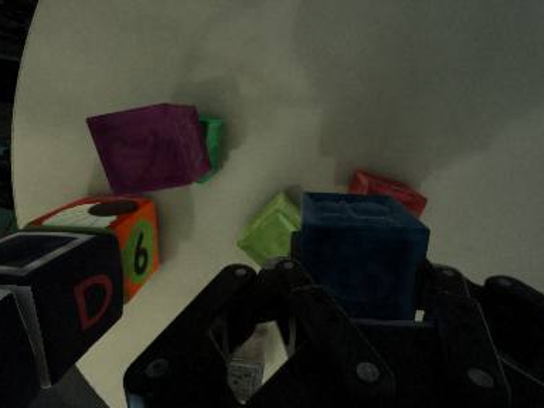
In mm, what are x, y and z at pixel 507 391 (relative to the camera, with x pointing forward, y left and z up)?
(61, -51, -40)

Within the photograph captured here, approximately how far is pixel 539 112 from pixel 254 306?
330mm

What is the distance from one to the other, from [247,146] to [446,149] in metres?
0.200

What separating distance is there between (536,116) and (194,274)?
389mm

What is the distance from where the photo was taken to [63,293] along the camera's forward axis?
198mm

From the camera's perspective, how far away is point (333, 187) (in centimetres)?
30.7

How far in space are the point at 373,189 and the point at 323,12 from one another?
0.535 feet

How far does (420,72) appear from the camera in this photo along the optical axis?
0.269 meters

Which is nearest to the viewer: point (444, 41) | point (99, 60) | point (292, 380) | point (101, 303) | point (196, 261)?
point (292, 380)

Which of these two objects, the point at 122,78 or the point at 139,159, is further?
the point at 122,78

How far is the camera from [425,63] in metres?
0.266

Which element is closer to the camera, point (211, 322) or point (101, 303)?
point (211, 322)

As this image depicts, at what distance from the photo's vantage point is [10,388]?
16.8 cm

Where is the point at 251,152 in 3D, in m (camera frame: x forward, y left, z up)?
(0.303, 0.020, 0.052)

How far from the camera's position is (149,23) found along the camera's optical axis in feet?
0.906

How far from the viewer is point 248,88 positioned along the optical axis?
0.285 meters

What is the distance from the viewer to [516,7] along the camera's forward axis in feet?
0.811
